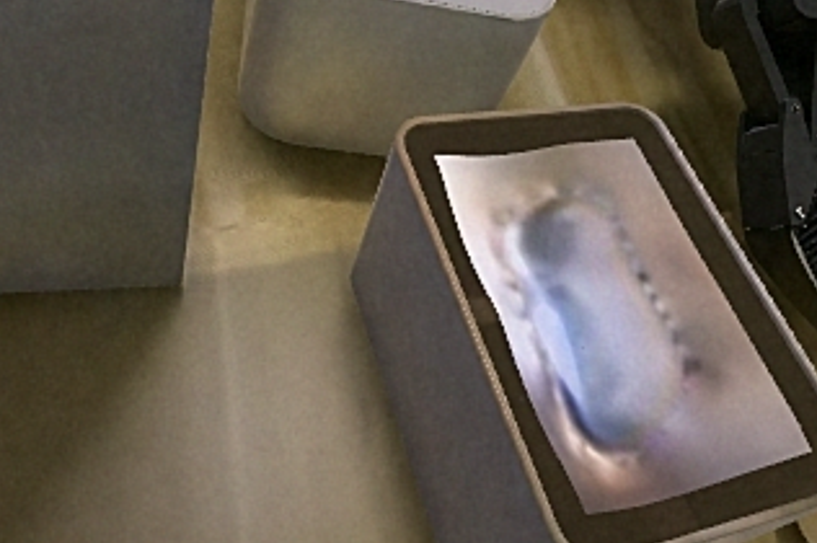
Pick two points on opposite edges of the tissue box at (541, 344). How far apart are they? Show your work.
Physical size: about 12.5 cm
Edges: (388, 396), (754, 274)
Apparent size = sqrt((754 - 388)^2 + (396 - 274)^2) = 386 px
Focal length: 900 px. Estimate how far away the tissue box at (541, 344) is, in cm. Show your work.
Depth = focal length * physical size / apparent size = 900 * 12.5 / 386 = 29.1 cm
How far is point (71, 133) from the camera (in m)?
0.24
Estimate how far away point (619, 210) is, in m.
0.29
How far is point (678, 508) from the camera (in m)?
0.31
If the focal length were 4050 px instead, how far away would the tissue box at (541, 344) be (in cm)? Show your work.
Depth = focal length * physical size / apparent size = 4050 * 12.5 / 386 = 131.2 cm
